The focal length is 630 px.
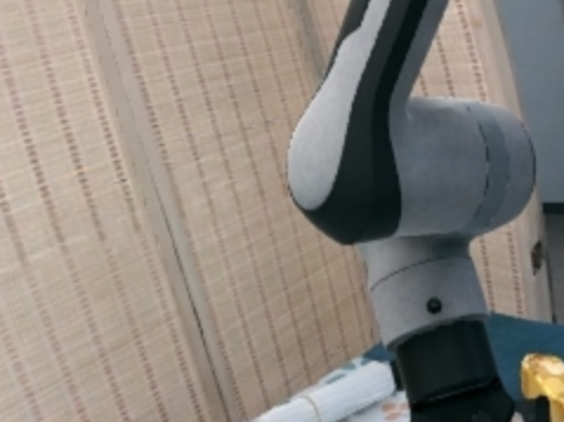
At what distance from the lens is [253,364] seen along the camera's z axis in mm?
1151

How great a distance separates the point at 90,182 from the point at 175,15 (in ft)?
1.162

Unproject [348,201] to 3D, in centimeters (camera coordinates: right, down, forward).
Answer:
(3.9, -0.6, 36.9)

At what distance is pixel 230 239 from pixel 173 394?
296mm

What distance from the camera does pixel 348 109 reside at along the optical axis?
362mm

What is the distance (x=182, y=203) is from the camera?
1048 millimetres

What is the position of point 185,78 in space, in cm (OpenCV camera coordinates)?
(-16.4, -23.3, 107.3)

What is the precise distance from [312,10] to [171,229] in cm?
58.4

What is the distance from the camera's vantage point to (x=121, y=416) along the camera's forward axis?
3.048 feet

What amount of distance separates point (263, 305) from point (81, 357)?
39.6cm

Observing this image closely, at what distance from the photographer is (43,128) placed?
86.8 centimetres

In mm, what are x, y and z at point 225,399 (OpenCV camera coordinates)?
(-99, 337, 1083)

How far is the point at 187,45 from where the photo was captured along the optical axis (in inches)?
42.63

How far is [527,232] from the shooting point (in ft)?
3.373

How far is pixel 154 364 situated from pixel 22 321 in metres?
0.245

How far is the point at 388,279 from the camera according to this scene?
1.527 ft

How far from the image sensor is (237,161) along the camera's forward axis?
1152 millimetres

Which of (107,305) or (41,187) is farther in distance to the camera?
(107,305)

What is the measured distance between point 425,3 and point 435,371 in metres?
0.250
